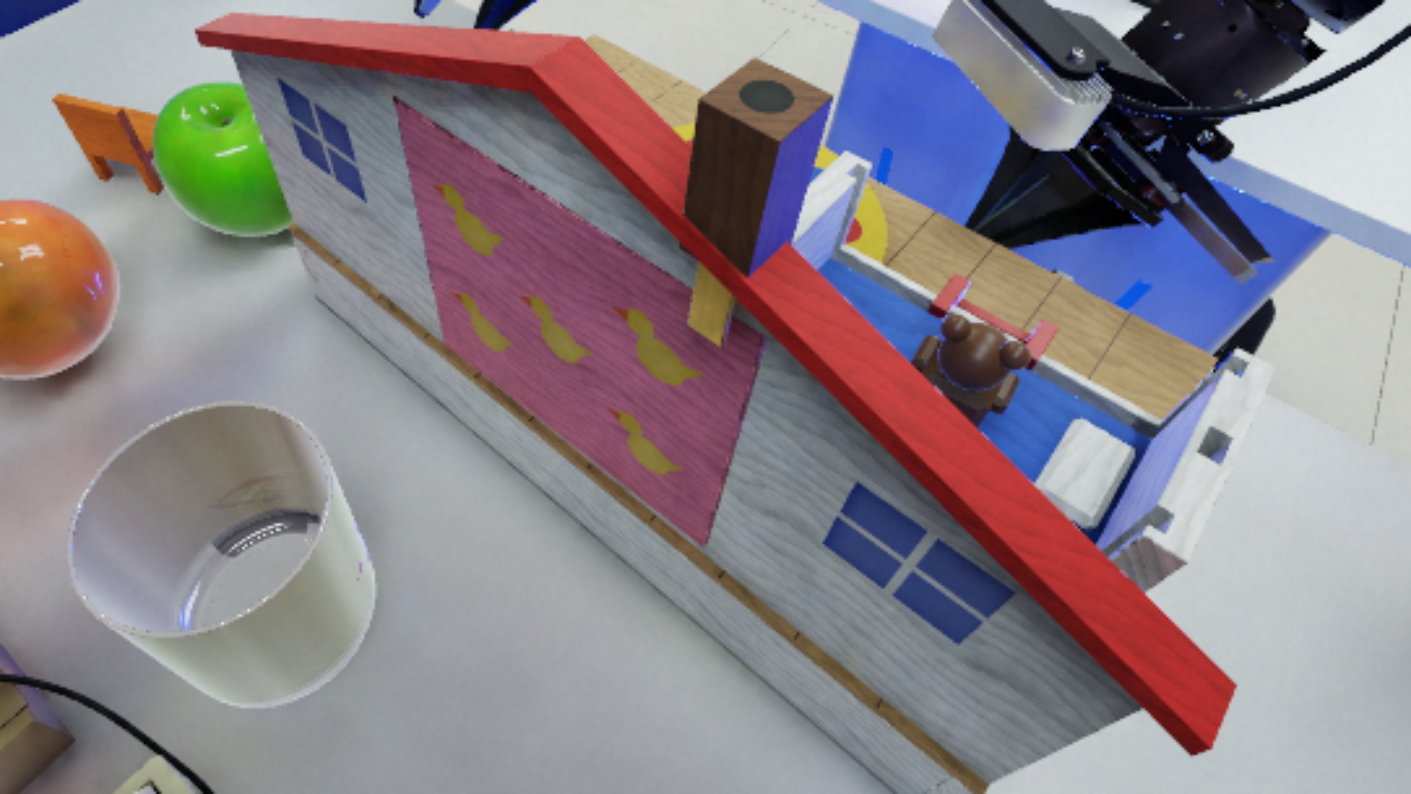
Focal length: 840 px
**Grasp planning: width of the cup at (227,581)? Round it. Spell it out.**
eleven centimetres

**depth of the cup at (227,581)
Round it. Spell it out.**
thirty-three centimetres

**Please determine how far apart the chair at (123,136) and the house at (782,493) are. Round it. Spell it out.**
thirty-nine centimetres

